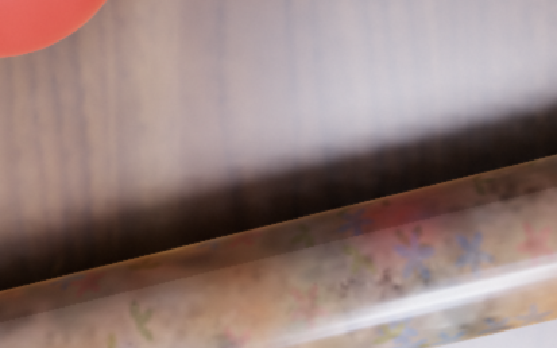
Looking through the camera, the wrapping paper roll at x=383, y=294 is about 29.4 cm away.
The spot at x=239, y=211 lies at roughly 32.9 cm from the camera.
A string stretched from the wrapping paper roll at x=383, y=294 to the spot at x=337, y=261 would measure 1.3 cm.
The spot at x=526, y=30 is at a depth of 31.3 cm.
